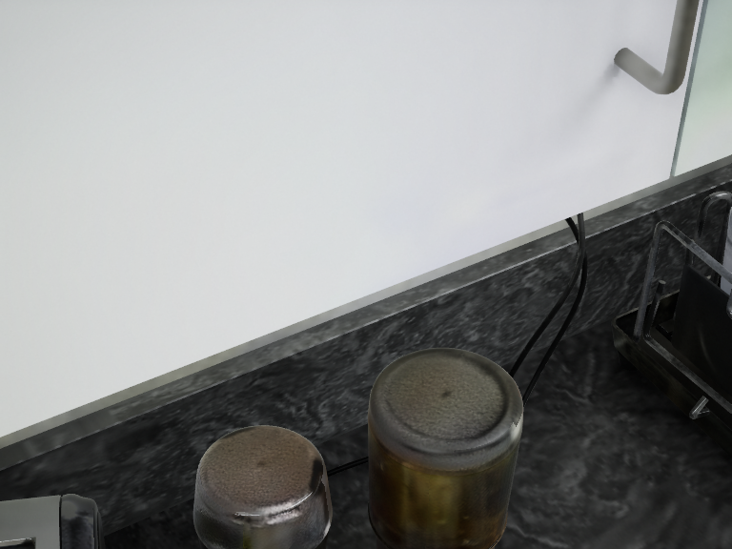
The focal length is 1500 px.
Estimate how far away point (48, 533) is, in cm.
82.9
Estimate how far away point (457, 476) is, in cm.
86.8
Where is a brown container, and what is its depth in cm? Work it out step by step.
Location: (396, 507)
Endpoints: (369, 486), (509, 499)
Apparent span = √((509 - 369)² + (499 - 486)²) = 141 px
Real span ≈ 8.6 cm
Distance = focal length × real span / apparent span = 1500 × 8.6 / 141 = 91.5 cm
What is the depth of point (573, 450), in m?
1.141
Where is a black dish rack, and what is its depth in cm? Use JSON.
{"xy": [667, 346], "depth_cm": 120.0}
